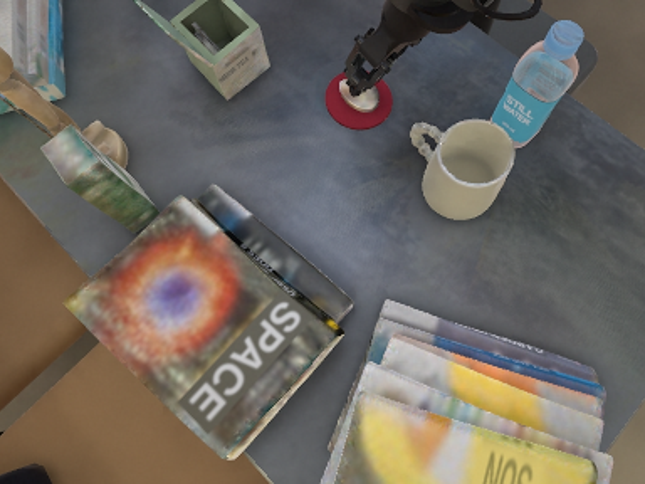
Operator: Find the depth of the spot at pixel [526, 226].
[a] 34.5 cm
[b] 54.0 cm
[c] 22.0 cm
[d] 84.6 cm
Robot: [b] 54.0 cm
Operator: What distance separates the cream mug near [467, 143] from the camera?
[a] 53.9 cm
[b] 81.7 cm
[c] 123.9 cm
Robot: [a] 53.9 cm
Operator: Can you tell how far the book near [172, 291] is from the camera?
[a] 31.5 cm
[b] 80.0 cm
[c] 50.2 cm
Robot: [c] 50.2 cm
